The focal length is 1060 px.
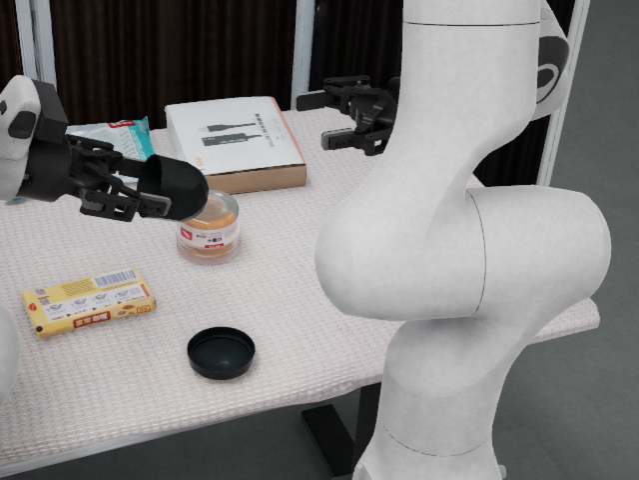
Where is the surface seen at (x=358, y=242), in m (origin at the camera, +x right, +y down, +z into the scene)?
(0.032, 0.002, 0.849)

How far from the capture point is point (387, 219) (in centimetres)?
84.8

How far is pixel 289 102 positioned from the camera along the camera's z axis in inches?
81.93

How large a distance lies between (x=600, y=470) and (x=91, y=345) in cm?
120.1

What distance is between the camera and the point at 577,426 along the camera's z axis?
86.04 inches

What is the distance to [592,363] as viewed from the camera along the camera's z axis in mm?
2348

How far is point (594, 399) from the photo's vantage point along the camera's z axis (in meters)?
2.254

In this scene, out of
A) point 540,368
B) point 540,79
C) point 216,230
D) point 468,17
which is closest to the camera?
point 468,17

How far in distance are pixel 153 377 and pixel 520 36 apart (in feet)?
2.085

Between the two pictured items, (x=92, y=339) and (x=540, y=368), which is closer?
(x=92, y=339)

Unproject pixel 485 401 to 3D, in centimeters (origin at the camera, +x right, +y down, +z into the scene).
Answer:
(14.9, 14.5, 95.4)

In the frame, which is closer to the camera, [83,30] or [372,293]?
[372,293]

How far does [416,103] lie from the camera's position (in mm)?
846

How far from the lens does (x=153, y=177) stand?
125.1 cm

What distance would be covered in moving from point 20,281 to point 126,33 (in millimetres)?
604

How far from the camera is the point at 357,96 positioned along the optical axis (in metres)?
1.301

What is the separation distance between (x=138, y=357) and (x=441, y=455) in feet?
1.460

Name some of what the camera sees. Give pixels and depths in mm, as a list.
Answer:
- yellow box (61,300): 1318 mm
- white cardboard box (236,129): 1644 mm
- black dice cup base tray (223,364): 1265 mm
